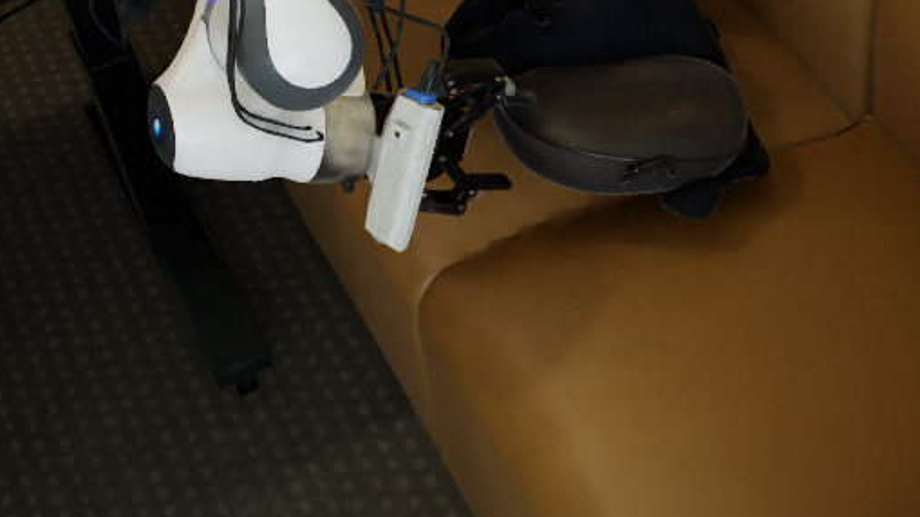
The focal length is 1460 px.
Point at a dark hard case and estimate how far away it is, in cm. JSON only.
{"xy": [694, 109], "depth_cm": 136.0}
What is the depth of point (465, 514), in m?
1.697
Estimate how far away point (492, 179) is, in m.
1.357
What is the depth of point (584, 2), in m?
1.400
